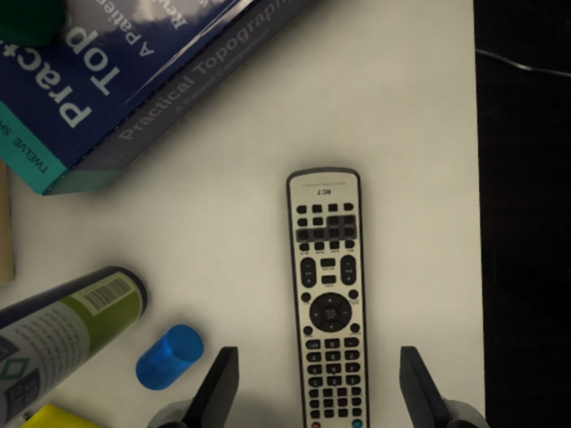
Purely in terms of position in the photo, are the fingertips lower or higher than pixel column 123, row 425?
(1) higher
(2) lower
(1)
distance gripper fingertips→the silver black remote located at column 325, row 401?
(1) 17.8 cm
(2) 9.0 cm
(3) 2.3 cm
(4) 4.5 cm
(2)
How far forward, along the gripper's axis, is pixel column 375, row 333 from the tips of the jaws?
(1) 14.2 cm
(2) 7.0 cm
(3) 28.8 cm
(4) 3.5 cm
(2)
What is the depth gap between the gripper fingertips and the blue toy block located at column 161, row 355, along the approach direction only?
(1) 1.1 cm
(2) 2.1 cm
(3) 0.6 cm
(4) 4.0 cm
(4)
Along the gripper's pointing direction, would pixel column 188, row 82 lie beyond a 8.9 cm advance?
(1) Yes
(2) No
(2)
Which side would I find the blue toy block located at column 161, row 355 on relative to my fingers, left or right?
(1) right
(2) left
(2)
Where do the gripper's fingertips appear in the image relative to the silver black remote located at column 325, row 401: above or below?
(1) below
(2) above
(2)
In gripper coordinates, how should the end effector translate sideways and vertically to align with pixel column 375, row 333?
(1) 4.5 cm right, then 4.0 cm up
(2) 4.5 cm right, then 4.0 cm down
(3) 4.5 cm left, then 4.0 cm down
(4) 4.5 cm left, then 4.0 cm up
(2)
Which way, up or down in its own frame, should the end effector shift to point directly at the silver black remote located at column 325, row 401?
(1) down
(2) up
(1)
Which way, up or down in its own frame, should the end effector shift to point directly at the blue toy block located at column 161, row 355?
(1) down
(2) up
(1)
